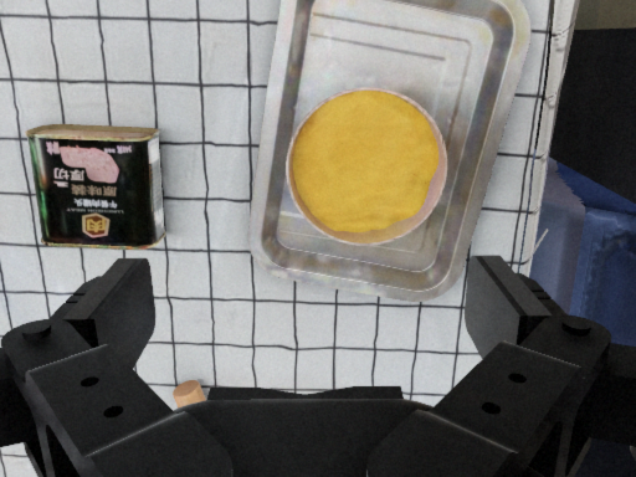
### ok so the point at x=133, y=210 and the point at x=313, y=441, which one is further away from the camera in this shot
the point at x=133, y=210

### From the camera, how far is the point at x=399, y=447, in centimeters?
6.1cm

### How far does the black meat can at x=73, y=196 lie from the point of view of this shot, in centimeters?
41.4cm

